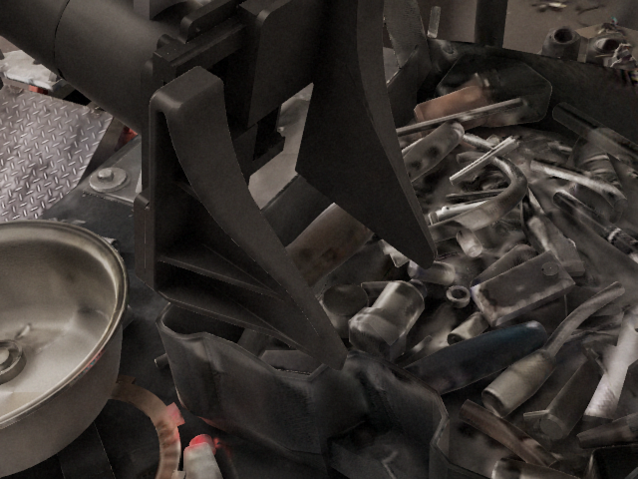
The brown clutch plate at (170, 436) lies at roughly 423 mm from the camera.
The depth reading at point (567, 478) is 350 mm.
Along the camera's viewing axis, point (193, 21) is 233 mm out.
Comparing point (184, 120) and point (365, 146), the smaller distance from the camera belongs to point (184, 120).
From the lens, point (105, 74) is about 272 mm away.
